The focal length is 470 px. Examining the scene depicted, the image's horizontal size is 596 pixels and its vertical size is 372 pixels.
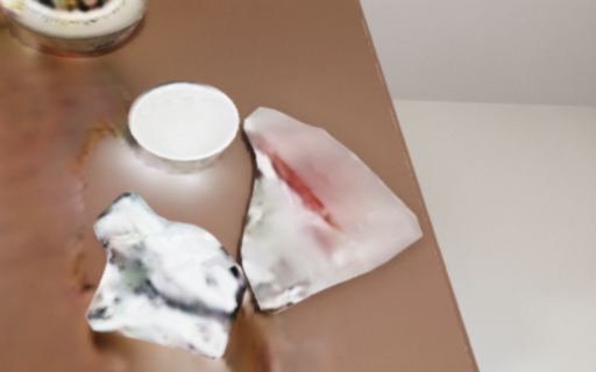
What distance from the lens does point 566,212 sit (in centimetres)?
166.3

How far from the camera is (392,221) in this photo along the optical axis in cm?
57.0

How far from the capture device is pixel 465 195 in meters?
1.63

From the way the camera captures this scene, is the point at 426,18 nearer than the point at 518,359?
No

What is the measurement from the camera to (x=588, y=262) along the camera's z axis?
1.55 meters

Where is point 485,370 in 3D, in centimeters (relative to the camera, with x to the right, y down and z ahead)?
(50.9, 49.9, 128.2)

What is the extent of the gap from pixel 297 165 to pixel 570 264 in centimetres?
132.6

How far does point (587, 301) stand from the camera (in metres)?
1.46

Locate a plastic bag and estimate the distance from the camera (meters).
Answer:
(353, 224), 0.552 meters

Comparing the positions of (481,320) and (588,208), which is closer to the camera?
(481,320)

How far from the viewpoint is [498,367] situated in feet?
4.24

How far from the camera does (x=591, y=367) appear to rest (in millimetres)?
1338

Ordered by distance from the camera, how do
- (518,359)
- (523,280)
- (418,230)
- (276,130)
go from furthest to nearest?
(523,280)
(518,359)
(276,130)
(418,230)

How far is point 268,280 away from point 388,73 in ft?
4.52

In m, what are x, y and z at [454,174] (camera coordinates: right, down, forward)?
(0.554, -0.039, 1.674)

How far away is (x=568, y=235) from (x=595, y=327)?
12.52 inches

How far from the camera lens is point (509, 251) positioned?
1522mm

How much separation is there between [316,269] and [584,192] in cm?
159.9
